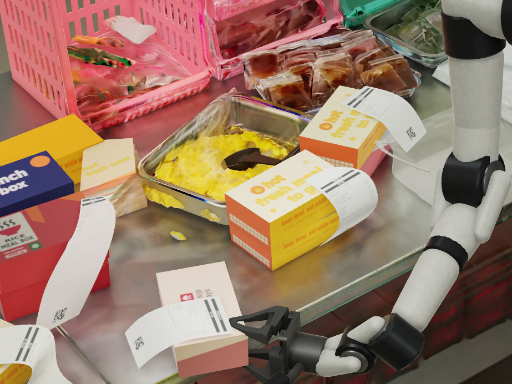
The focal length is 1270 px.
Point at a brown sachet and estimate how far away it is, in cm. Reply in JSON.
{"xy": [329, 80], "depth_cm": 239.1}
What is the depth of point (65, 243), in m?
1.94
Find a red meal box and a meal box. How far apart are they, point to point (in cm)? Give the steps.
Red meal box: pixel (39, 246), depth: about 192.5 cm
Meal box: pixel (294, 202), depth: about 201.3 cm
Offset across the image: about 39.5 cm
Depth offset = 201.3 - 192.5 = 8.8 cm
Distance = sqrt(offset across the image^2 + depth offset^2) = sqrt(39.5^2 + 8.8^2) = 40.5 cm
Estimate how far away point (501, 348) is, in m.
2.75
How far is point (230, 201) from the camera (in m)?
2.04
